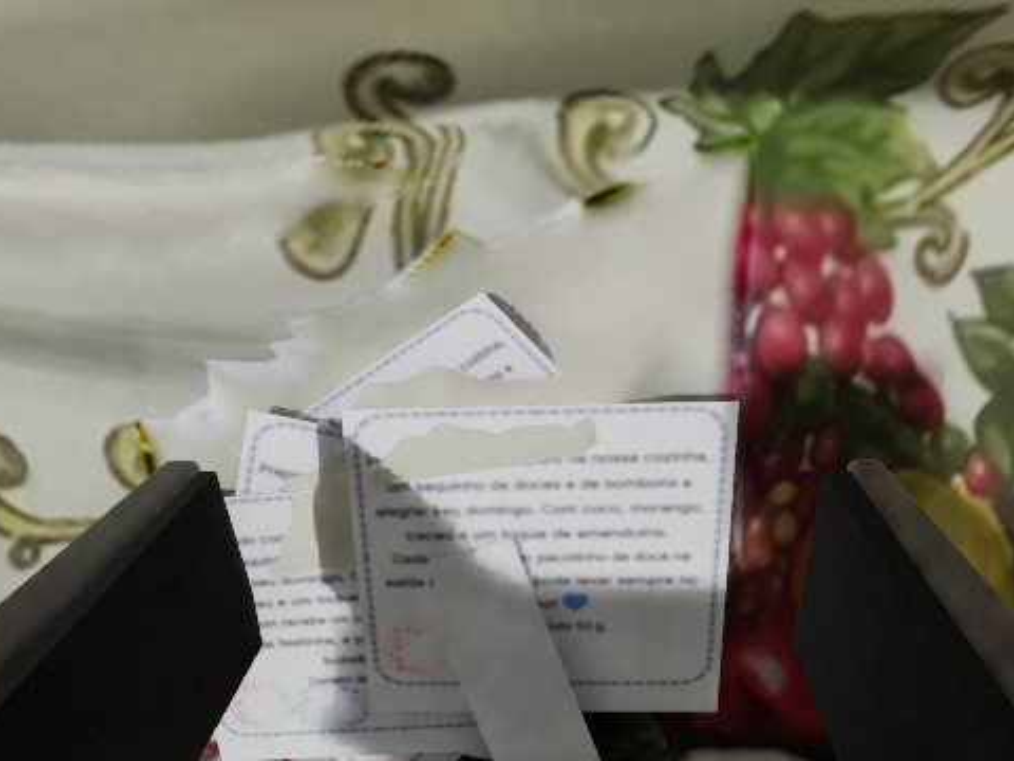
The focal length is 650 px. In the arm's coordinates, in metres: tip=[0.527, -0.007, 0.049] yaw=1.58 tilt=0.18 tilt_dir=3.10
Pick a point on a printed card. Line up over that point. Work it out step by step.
Printed card: pixel (632, 508)
Spot straight below the gripper: (535, 497)
Gap right in the image: about 0.015 m
Gap up in the image: about -0.001 m
Image right, in the arm's axes = (cos(yaw), sin(yaw)) = (cos(1.58), sin(1.58)) = (-0.009, 1.000)
Image up, in the arm's axes = (-sin(yaw), cos(yaw)) = (-1.000, -0.009)
Move = gap right * image right + gap up * image up = 0.015 * (-0.009, 1.000) + (-0.001) * (-1.000, -0.009) = (0.001, 0.015) m
Goal = tip + move = (0.527, -0.007) + (0.001, 0.015) = (0.528, 0.008) m
Distance to move = sqrt(0.001^2 + 0.015^2) = 0.015 m
Lined up to begin with (within 0.02 m)? 0.015 < 0.02, so yes
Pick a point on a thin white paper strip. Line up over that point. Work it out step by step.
Thin white paper strip: pixel (548, 715)
Spot straight below the gripper: (535, 497)
Gap right in the image: about 0.002 m
Gap up in the image: about -0.039 m
Image right, in the arm's axes = (cos(yaw), sin(yaw)) = (cos(1.58), sin(1.58)) = (-0.009, 1.000)
Image up, in the arm's axes = (-sin(yaw), cos(yaw)) = (-1.000, -0.009)
Move = gap right * image right + gap up * image up = 0.002 * (-0.009, 1.000) + (-0.039) * (-1.000, -0.009) = (0.039, 0.002) m
Goal = tip + move = (0.527, -0.007) + (0.039, 0.002) = (0.566, -0.005) m
Distance to move = sqrt(0.039^2 + 0.002^2) = 0.039 m
Lined up to begin with (within 0.02 m)? 0.039 >= 0.02, so no
